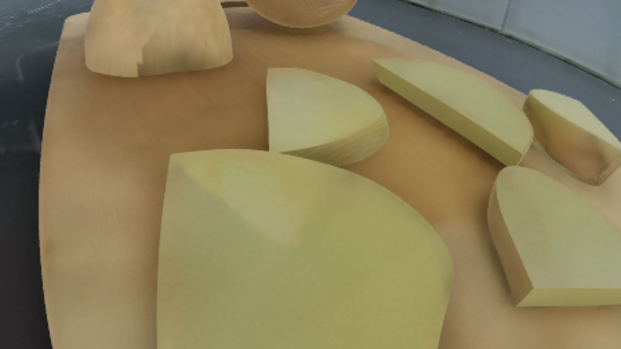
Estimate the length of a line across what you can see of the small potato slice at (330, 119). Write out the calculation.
Real span ≈ 2.8 cm
Endpoints: (267, 105), (389, 133)
Apparent span = √((389 - 267)² + (133 - 105)²) = 125 px
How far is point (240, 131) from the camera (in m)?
0.072
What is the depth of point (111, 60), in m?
0.088
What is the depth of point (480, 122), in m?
0.076
